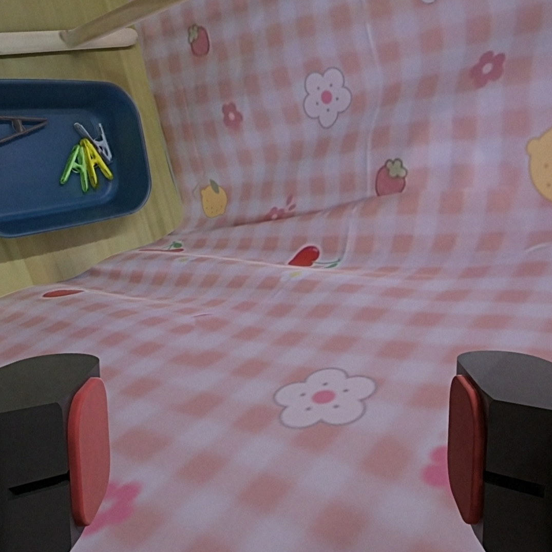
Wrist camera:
Query: What is the distance between the camera and the drying rack at (112, 26) (cm)?
Result: ~63.8 cm
Query: The dark gray clothespin at (22, 130): less than 40 cm from camera? Return a boolean.
Result: False
Query: Distance from pixel (520, 449) to the green clothespin at (70, 163) (cm)?
Result: ~69.9 cm
